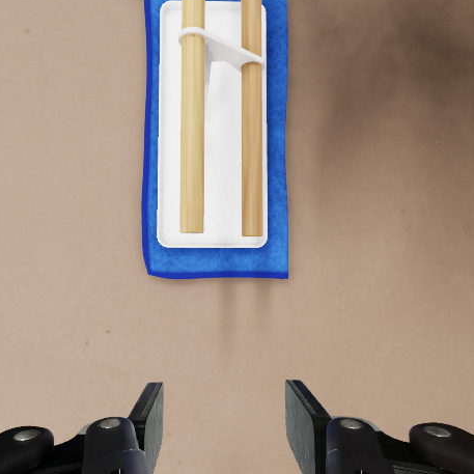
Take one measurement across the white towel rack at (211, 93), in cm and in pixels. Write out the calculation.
True size ≈ 25.0 cm
Edge pixels: (212, 1), (212, 247)
Size in the image = 247 − 1 = 246 px
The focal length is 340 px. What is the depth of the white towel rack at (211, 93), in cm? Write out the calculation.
Distance from the camera = focal length × true size / size in the image = 340 × 25.0 / 246 = 34.6 cm
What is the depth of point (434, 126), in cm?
35.0
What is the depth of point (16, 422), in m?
0.325
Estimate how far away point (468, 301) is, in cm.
33.8
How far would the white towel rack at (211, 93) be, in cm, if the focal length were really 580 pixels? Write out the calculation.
Distance from the camera = focal length × true size / size in the image = 580 × 25.0 / 246 = 58.9 cm
